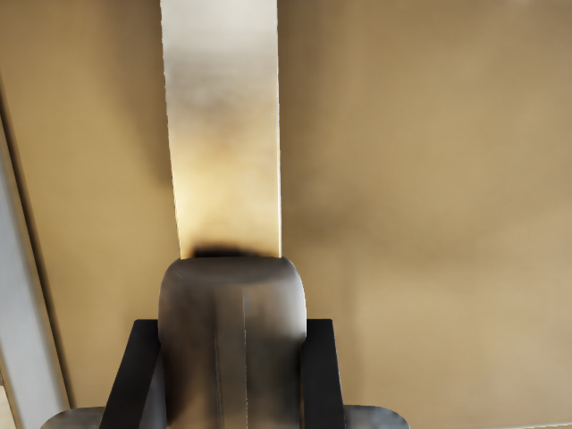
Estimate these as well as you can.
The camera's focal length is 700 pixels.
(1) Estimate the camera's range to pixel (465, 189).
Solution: ~17.8 centimetres.
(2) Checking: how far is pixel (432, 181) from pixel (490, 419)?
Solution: ~8.5 centimetres.
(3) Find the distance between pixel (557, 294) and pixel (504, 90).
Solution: ~6.3 centimetres.
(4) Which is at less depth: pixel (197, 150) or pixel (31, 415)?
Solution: Pixel (197, 150).
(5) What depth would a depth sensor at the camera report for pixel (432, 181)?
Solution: ~17.7 centimetres.
